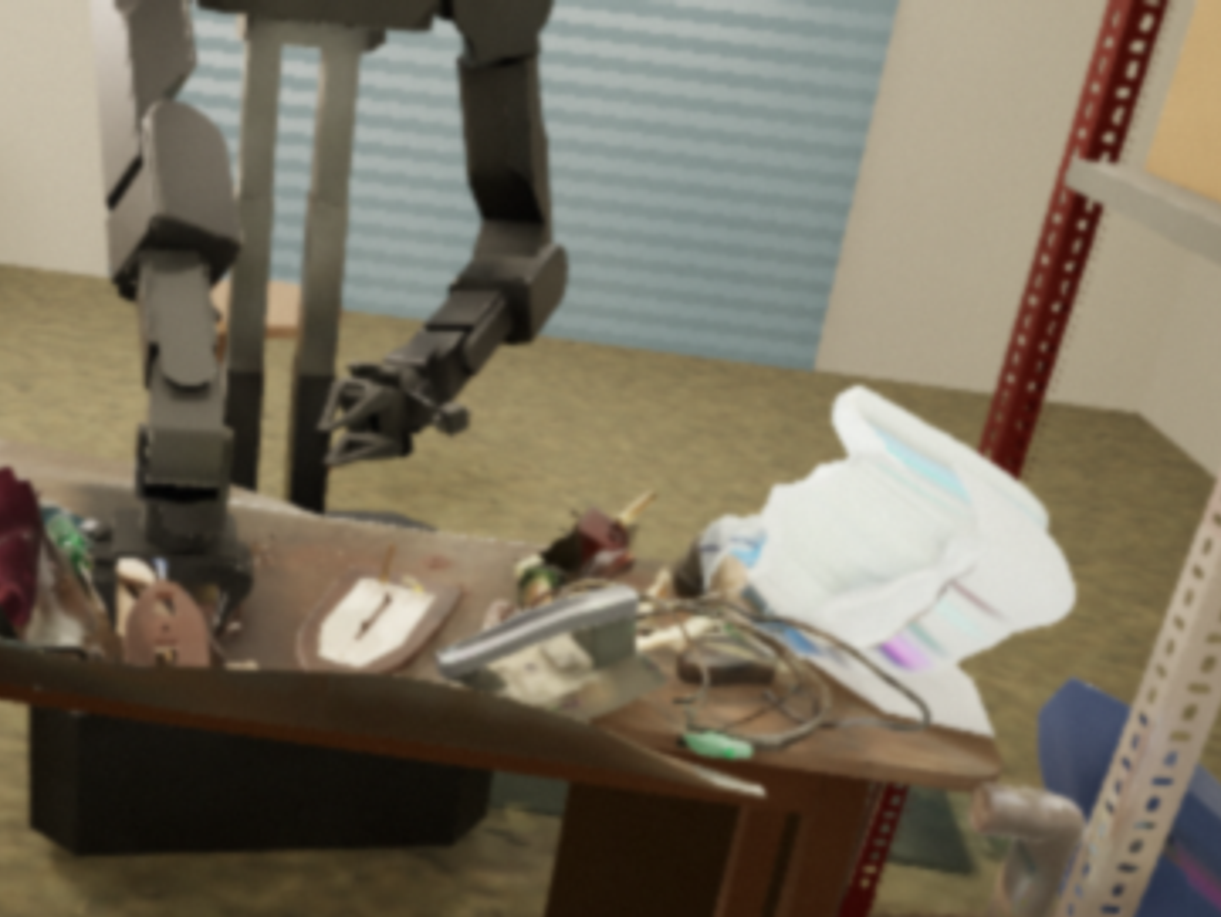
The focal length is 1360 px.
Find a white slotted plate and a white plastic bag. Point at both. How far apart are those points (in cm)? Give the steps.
White slotted plate: pixel (370, 600), depth: about 134.5 cm
White plastic bag: pixel (908, 590), depth: about 123.0 cm
Difference in the image plane: about 49.1 cm
Depth difference = 134.5 - 123.0 = 11.5 cm
Total distance = sqrt(difference in the image plane^2 + depth difference^2) = sqrt(49.1^2 + 11.5^2) = 50.4 cm
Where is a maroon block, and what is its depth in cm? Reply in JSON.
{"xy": [583, 549], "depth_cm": 145.1}
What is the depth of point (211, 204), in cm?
118.8
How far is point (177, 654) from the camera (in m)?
1.197
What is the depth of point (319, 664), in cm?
122.5
